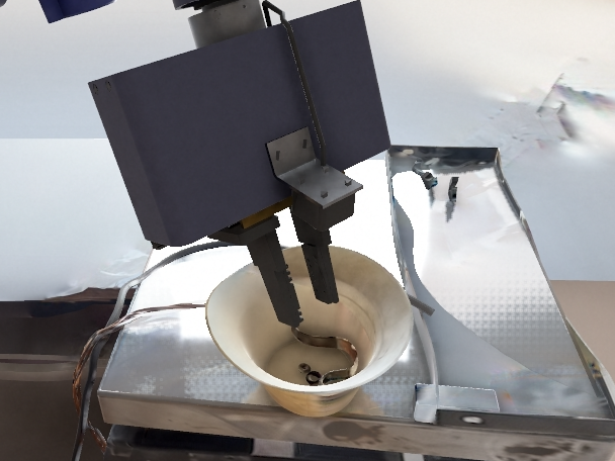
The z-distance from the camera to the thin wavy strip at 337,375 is 476mm.
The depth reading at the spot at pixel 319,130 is 310mm.
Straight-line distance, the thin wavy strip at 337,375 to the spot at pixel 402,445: 74mm.
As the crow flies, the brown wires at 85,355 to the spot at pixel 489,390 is 344mm.
